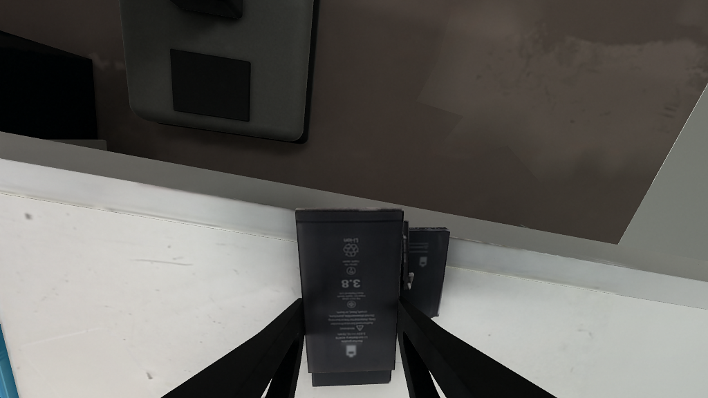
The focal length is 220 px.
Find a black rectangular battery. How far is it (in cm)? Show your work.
Location: (339, 271)
Opposite edges: (301, 292), (411, 283)
Span in pixels = sqrt((411 - 301)^2 + (292 - 283)^2) = 110 px
Real span: about 4.8 cm
Depth = focal length * real span / span in pixels = 220 * 4.8 / 110 = 9.6 cm
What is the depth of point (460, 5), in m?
0.729
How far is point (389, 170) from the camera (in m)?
0.861
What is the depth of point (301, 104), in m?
0.626
